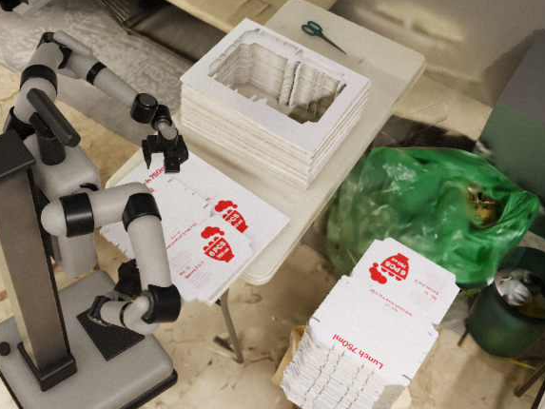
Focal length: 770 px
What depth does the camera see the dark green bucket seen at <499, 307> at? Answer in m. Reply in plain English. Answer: Close to 2.68 m.
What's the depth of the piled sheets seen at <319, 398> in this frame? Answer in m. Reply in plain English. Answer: It's about 2.16 m away.
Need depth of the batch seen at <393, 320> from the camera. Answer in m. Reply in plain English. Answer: Maybe 2.00 m.
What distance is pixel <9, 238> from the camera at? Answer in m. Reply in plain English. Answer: 1.78 m, roughly.
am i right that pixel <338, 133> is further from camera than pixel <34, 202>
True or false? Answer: true
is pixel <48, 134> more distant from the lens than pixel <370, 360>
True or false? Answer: false
